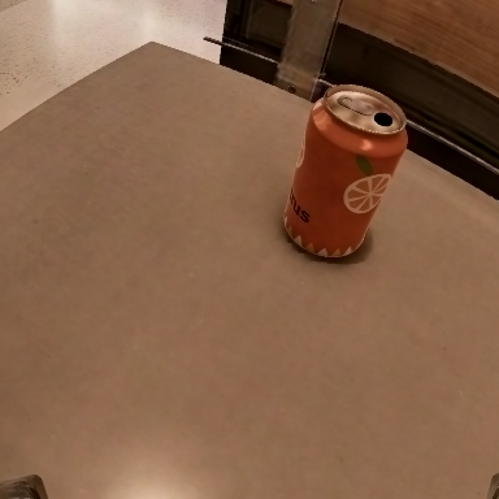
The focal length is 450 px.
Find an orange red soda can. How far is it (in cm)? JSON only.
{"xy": [343, 164], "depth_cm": 26.4}
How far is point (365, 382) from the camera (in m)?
0.293
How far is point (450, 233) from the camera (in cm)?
38.9
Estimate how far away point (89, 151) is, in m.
0.369
